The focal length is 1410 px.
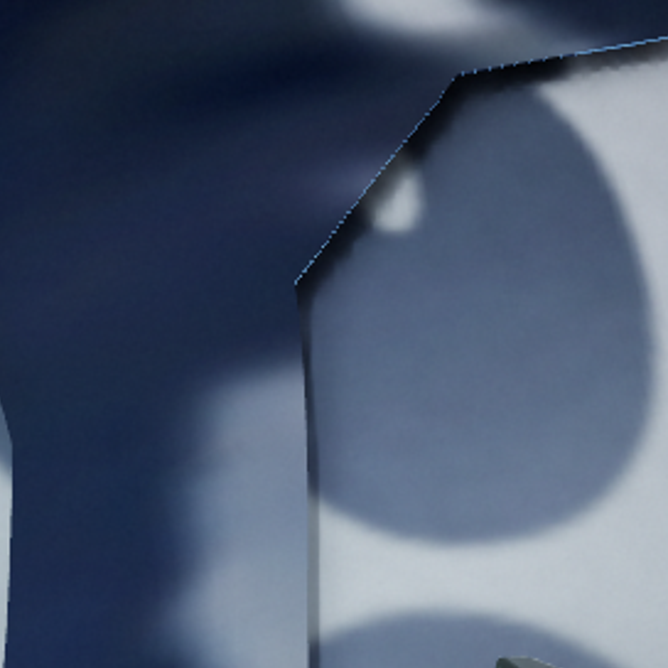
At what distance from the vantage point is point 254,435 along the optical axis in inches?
5.63

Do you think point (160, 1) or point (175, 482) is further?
point (160, 1)

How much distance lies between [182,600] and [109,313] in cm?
3.2

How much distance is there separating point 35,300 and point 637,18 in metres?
0.08

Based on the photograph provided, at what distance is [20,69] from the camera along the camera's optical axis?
159mm

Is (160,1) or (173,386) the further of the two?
(160,1)

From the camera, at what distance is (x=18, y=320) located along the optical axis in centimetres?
14.6

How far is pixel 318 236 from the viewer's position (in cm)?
15.4

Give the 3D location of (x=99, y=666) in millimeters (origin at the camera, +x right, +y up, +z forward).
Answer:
(-22, -32, 131)

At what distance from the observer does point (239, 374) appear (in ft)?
0.48

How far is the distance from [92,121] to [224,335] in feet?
0.10

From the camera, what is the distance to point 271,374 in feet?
0.48

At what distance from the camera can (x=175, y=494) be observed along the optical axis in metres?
0.14

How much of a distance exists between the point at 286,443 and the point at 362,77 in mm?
45

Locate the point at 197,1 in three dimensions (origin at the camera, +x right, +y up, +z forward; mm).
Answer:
(-16, 38, 165)

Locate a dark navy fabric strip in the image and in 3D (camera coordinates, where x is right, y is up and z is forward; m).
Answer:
(187, 92), at (-0.016, 0.027, 0.158)

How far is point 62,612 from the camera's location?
0.13 metres
